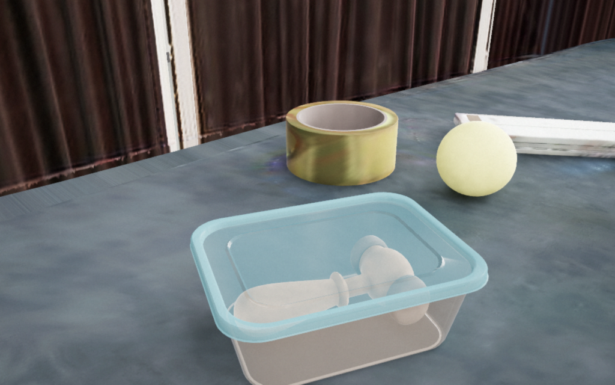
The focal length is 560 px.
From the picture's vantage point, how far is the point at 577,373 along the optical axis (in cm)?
32.7

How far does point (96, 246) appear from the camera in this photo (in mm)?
459

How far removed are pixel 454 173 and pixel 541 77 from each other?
0.551 metres

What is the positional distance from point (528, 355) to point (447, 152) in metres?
0.222

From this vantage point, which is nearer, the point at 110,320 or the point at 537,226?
the point at 110,320

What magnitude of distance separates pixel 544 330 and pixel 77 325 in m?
0.305

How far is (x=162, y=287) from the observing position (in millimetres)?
406

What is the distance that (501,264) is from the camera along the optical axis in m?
0.432

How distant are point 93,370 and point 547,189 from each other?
0.441m

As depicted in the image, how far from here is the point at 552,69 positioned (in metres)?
1.012

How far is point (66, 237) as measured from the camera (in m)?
0.473

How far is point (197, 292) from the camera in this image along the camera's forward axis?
40.1 centimetres

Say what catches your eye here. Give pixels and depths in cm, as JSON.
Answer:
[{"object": "yellow ball", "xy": [487, 156], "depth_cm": 49.8}, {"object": "yellow tape roll", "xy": [315, 139], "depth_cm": 54.9}]

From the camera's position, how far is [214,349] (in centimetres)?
34.7

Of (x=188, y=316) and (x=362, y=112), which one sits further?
(x=362, y=112)

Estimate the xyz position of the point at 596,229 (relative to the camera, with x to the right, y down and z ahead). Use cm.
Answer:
(24.8, 3.2, 48.1)

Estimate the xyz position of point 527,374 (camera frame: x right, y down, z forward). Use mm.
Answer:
(128, 106, 327)
